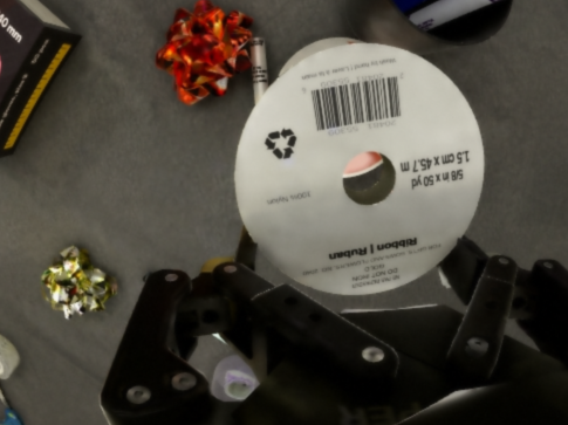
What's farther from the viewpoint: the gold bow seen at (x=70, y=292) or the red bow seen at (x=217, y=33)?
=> the gold bow
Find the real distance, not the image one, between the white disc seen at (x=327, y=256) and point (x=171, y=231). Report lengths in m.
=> 0.188 meters
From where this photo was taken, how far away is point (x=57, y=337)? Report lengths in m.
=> 0.331 meters
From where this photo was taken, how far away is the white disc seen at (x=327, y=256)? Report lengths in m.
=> 0.141 meters
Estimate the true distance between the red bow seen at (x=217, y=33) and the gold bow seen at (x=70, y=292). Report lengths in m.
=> 0.249 meters
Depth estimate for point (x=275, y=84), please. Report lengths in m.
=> 0.120 meters
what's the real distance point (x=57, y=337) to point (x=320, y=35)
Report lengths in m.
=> 0.395 meters
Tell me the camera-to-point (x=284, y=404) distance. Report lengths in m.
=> 0.068 meters
